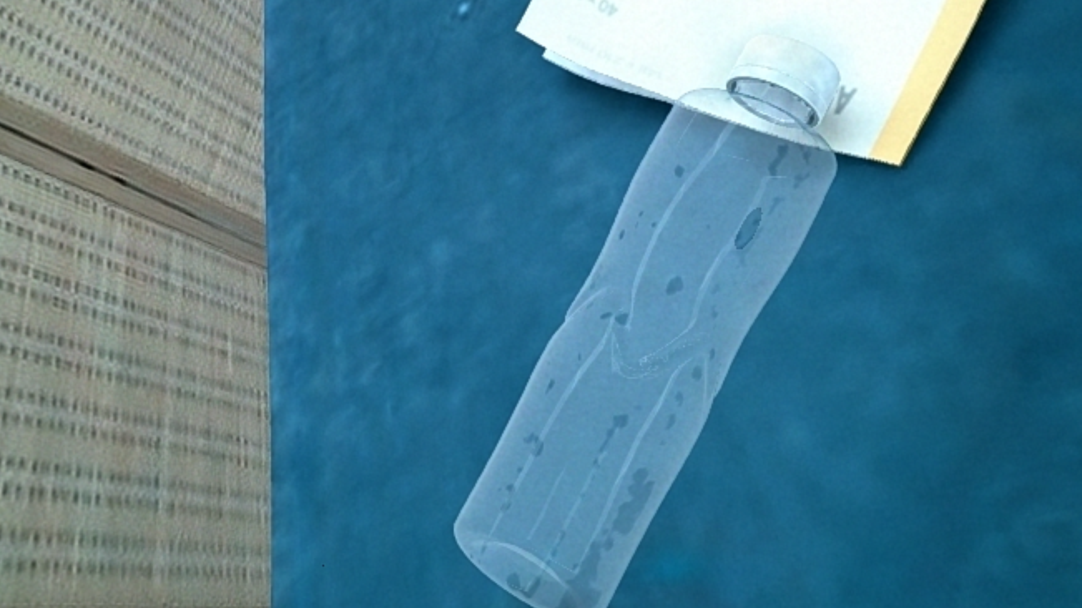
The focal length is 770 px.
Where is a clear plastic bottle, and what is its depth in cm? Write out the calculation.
Pixel: (552, 524)
Edges: (517, 597), (781, 88)
Span in the image = sqrt((781 - 517)**2 + (597 - 88)**2) = 573 px
Real span ~ 16.7 cm
Distance = focal length * real span / span in the image = 770 * 16.7 / 573 = 22.4 cm
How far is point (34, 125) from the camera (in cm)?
84.5
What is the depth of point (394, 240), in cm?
36.0
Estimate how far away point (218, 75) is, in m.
1.03
